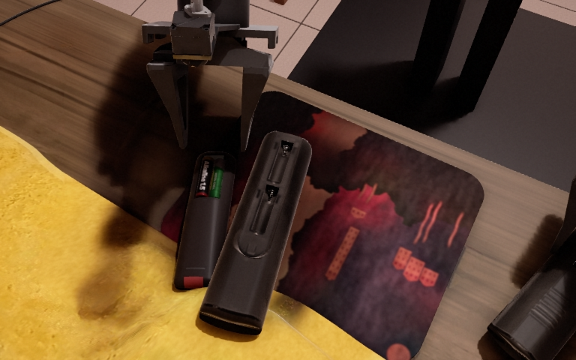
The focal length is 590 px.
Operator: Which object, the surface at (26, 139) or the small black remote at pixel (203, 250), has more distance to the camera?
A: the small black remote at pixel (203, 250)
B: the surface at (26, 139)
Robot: B: the surface at (26, 139)
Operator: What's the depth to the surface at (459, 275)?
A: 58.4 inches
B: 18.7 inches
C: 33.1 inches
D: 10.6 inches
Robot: B: 18.7 inches
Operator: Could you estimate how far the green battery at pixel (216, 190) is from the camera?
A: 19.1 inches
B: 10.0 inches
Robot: A: 19.1 inches
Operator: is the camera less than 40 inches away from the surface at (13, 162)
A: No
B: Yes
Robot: B: Yes
